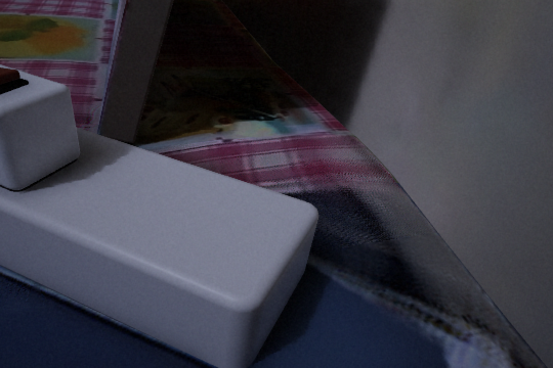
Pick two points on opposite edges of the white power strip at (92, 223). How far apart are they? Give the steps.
Physical size: about 5.2 cm
Endpoints: (60, 293), (130, 145)
Size in pixels = sqrt((130 - 60)^2 + (293 - 145)^2) = 164 px
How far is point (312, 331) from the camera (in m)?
0.117
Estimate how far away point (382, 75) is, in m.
0.242
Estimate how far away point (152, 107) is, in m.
0.237
